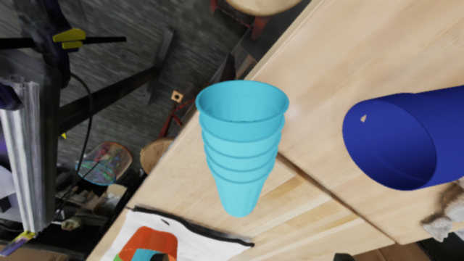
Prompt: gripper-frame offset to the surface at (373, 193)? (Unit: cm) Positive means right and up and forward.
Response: +24.2, -9.1, +14.9

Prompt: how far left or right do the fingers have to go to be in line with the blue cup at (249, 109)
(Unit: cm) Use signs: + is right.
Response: +0.9

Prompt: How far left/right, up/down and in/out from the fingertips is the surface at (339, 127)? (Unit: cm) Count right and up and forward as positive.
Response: +12.7, +4.1, +11.1

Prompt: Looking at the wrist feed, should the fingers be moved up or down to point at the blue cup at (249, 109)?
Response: up

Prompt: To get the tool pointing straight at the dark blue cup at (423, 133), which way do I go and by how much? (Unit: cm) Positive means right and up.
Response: +21.9, +3.8

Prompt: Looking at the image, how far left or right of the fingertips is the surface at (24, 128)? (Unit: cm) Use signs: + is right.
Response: -33.3

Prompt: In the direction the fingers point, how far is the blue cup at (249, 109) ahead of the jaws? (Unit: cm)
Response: 9.6

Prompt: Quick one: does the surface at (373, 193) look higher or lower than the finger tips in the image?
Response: higher

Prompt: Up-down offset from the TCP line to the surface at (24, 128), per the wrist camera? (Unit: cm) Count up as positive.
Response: +2.9

